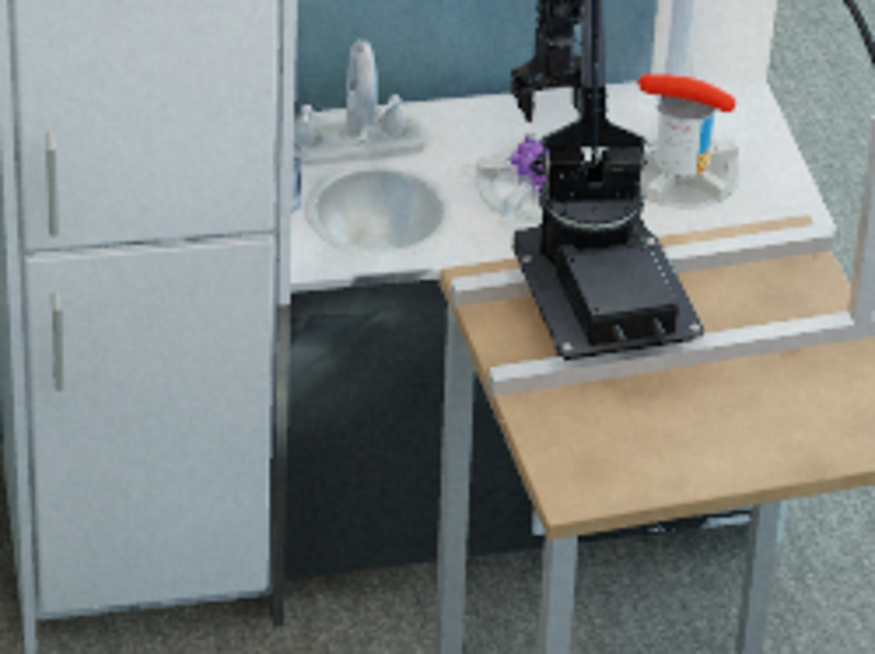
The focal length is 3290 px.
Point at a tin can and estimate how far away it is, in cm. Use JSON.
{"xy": [673, 127], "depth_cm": 359.1}
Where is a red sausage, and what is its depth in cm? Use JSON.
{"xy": [673, 82], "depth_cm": 359.2}
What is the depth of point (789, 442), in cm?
313.4
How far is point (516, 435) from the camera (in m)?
3.123
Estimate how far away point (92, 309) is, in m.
3.410
